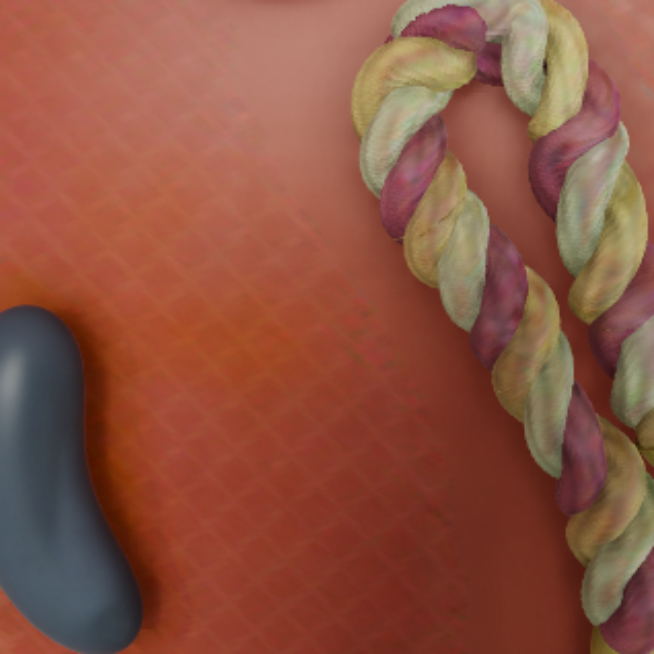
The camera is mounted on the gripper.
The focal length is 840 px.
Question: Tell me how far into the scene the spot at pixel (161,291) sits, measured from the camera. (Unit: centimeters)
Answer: 17.1 cm

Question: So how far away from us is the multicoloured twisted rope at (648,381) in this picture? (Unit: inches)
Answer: 6.0 in

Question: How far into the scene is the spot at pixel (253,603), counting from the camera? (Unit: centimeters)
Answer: 18.3 cm

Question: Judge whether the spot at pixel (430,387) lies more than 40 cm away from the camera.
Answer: nope

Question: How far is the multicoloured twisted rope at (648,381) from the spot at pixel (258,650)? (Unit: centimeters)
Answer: 10.0 cm

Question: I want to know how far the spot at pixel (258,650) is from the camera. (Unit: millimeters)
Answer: 185 mm

